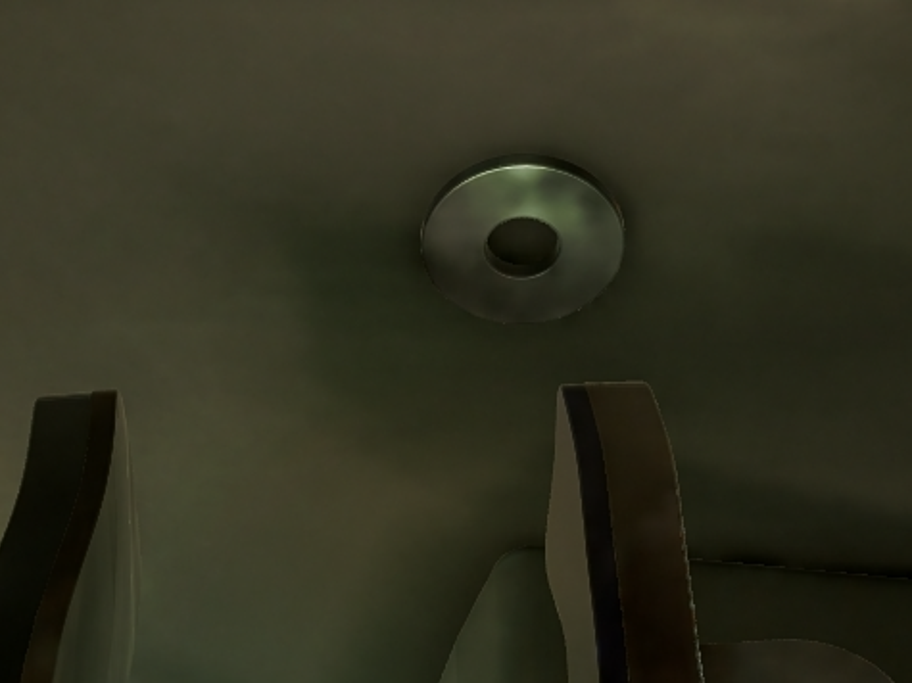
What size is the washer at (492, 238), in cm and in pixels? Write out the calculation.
Physical size ≈ 1.9 cm
Opposite edges: (420, 238), (625, 238)
Size in pixels = 625 − 420 = 205 px
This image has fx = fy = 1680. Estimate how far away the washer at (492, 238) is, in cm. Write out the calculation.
Depth = focal length × physical size ÷ size in pixels = 1680 × 1.9 ÷ 205 = 15.6 cm
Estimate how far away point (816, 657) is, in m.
0.114
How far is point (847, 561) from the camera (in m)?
0.190
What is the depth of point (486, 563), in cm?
19.3
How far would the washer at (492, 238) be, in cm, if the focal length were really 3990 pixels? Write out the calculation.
Depth = focal length × physical size ÷ size in pixels = 3990 × 1.9 ÷ 205 = 37.0 cm
